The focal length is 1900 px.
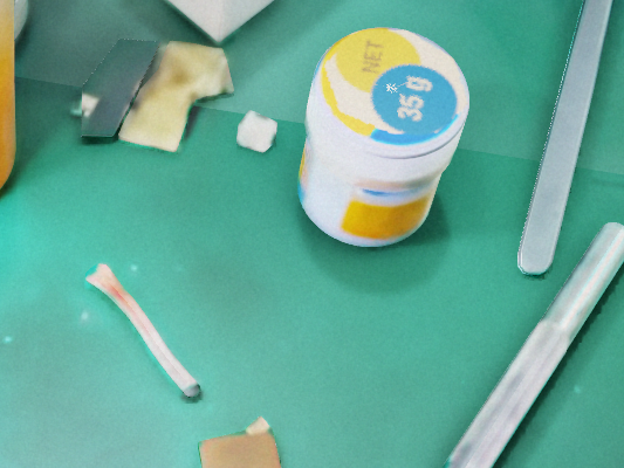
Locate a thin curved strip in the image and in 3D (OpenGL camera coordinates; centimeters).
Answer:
(166, 360), at (-2.8, -2.5, -36.9)

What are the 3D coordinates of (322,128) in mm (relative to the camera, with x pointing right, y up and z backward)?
(2, 20, -365)

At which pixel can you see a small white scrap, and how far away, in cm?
[265,131], 40.0 cm

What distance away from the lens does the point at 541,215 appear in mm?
397

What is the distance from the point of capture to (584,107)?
411 millimetres

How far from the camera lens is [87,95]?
399 millimetres

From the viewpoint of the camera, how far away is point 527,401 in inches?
14.50

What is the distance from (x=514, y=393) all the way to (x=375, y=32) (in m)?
0.076

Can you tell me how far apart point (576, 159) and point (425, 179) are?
4.8cm

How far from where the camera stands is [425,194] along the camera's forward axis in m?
0.380

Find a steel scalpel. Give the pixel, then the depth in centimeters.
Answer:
(485, 446), 36.1 centimeters

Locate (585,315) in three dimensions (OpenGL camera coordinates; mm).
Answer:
(55, -16, -382)

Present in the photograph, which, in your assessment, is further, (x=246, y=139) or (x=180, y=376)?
(x=246, y=139)

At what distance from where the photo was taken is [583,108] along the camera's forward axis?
0.411 meters

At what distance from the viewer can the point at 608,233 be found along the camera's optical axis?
39.1 centimetres

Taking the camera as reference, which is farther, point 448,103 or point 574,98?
point 574,98

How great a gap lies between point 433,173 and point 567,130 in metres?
0.049

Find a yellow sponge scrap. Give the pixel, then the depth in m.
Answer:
[156, 110], 0.399 m

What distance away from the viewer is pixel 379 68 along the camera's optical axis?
0.370 meters
